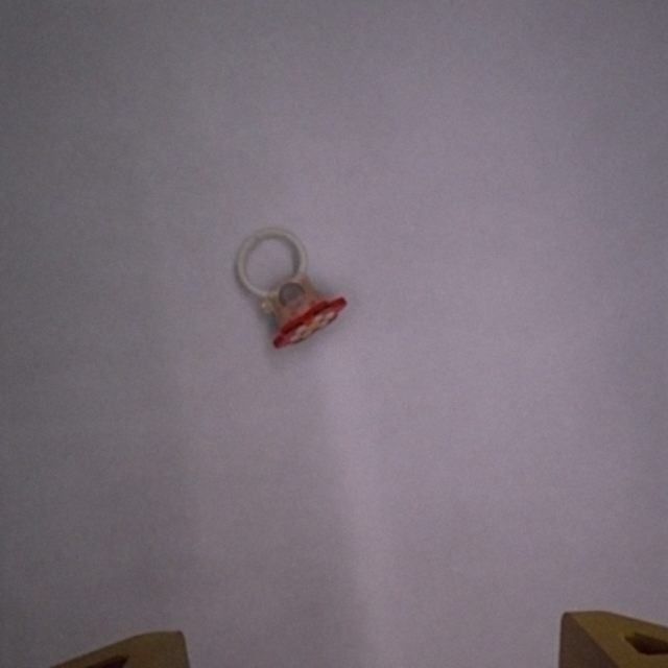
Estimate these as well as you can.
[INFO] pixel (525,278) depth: 8.0in
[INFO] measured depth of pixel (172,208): 8.1in
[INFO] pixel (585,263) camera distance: 8.0in
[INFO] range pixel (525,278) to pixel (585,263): 0.7in
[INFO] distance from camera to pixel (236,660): 8.3in
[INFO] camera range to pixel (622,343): 8.0in
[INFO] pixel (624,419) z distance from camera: 8.0in
